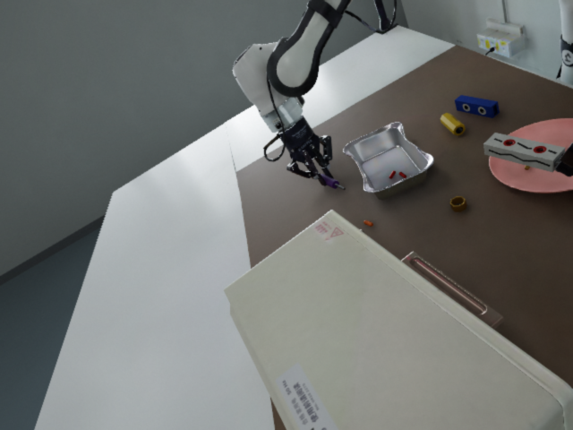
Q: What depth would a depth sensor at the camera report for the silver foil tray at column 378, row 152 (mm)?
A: ~965 mm
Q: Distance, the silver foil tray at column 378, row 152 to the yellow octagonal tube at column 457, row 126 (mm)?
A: ~189 mm
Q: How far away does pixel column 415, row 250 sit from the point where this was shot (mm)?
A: ~709 mm
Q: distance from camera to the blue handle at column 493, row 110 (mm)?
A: ~855 mm
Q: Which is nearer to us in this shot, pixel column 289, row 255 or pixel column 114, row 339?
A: pixel column 289, row 255
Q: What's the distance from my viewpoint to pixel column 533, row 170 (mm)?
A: ~704 mm
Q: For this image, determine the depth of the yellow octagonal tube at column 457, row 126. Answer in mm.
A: ~862 mm
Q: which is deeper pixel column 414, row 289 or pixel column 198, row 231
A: pixel column 198, row 231
